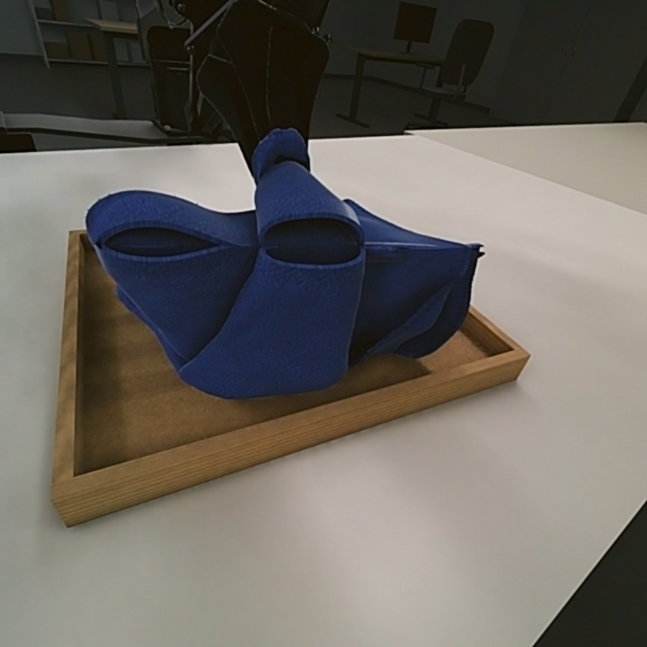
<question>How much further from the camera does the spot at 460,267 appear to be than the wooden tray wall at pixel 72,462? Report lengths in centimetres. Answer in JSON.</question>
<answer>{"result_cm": 3.7}</answer>
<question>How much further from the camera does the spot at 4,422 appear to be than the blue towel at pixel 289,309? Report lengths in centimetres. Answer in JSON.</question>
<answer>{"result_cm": 5.1}</answer>
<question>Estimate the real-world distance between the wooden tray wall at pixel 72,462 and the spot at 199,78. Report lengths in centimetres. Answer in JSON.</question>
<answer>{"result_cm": 19.8}</answer>
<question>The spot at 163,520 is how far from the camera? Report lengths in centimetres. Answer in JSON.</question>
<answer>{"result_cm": 18.5}</answer>
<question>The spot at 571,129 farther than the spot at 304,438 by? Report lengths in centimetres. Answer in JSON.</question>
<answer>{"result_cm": 110.2}</answer>
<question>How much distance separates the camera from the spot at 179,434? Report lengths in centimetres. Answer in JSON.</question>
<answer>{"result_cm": 21.3}</answer>
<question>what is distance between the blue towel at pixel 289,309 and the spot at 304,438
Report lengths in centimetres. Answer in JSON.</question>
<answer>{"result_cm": 8.7}</answer>
